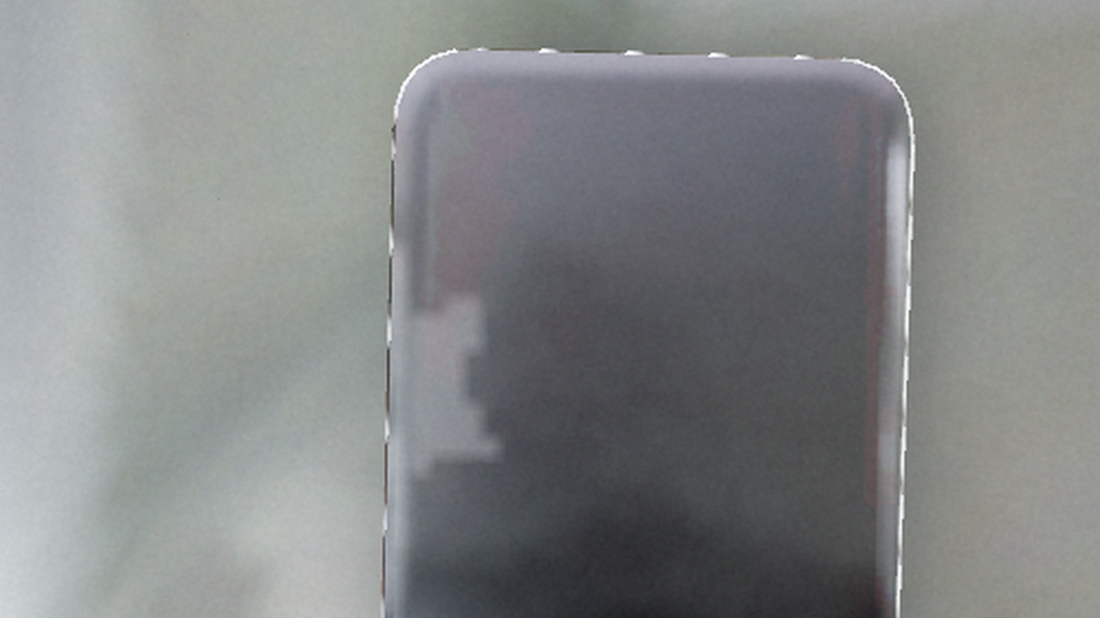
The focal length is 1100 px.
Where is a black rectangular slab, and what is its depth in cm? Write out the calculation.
Position in the image: (575, 223)
Opposite edges: (383, 515), (901, 527)
Size in pixels = sqrt((901 - 383)**2 + (527 - 515)**2) = 518 px
Actual size ~ 7.7 cm
Distance = focal length * actual size / size in pixels = 1100 * 7.7 / 518 = 16.4 cm
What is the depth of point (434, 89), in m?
0.164
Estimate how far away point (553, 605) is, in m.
0.165
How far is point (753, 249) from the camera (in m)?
0.164
